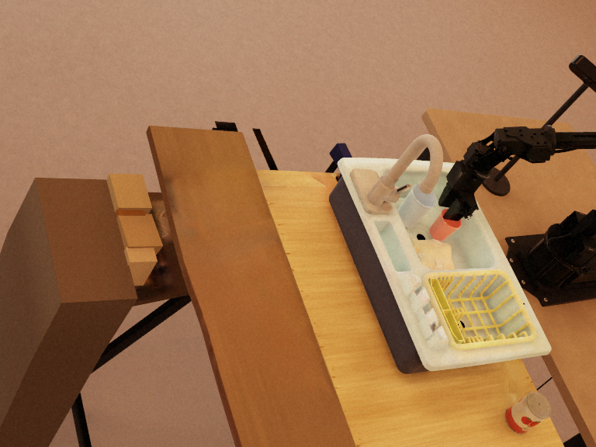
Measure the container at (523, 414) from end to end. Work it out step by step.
Actual span ≈ 7.3 cm
Edge pixels: (509, 426), (546, 399)
Span in the image = sqrt((546 - 509)^2 + (426 - 399)^2) = 46 px
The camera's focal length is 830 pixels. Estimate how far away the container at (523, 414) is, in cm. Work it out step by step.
Depth = focal length * actual span / span in the image = 830 * 7.3 / 46 = 131.7 cm
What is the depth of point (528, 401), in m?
1.271
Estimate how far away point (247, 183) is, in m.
1.220
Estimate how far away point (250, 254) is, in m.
1.141
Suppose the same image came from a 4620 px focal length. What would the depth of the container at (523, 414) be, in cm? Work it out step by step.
Depth = focal length * actual span / span in the image = 4620 * 7.3 / 46 = 733.2 cm
